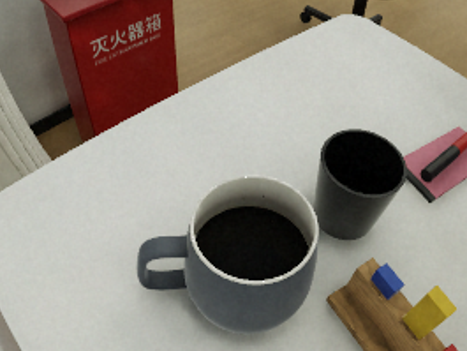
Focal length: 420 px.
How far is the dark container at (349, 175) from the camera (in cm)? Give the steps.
Actual span: about 9.1 cm
Edges: (351, 239), (368, 130)
Span in the image = sqrt((368 - 351)^2 + (239 - 130)^2) = 110 px
Depth = focal length * actual span / span in the image = 420 * 9.1 / 110 = 34.7 cm
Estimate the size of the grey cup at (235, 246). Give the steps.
Actual span: about 10.3 cm
Edges: (200, 313), (273, 178)
Span in the image = sqrt((273 - 200)^2 + (313 - 178)^2) = 153 px
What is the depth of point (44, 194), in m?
0.368
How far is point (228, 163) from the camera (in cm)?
40.2
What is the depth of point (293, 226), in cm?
30.4
